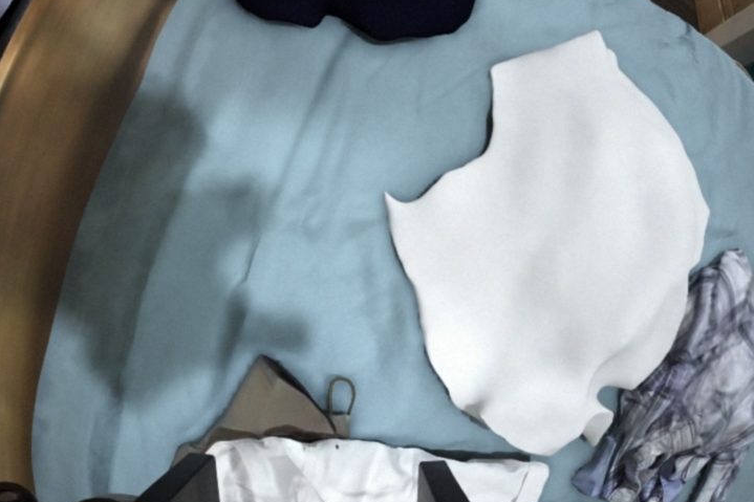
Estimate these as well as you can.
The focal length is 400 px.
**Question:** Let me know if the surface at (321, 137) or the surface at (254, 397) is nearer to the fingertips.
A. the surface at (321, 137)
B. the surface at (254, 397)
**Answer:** B

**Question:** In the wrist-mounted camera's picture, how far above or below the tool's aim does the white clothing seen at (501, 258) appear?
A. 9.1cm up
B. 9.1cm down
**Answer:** A

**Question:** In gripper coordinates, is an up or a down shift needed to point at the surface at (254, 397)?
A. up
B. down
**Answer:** B

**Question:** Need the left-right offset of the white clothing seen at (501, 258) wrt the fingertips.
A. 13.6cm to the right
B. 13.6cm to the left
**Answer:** A

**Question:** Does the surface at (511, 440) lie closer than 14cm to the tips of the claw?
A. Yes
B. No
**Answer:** B

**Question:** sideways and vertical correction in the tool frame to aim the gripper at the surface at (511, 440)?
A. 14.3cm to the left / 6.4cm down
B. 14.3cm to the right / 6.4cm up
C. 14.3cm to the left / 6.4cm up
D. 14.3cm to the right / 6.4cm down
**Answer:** D

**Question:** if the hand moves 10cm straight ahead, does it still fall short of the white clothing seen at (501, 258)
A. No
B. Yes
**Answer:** B

